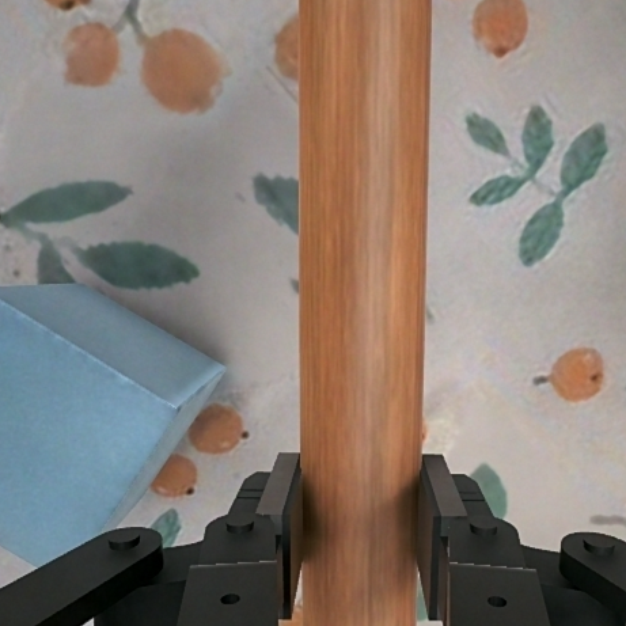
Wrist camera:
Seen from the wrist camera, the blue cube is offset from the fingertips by nine centimetres to the left.
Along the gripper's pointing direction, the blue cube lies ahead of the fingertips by four centimetres.
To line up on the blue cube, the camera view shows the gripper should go up.
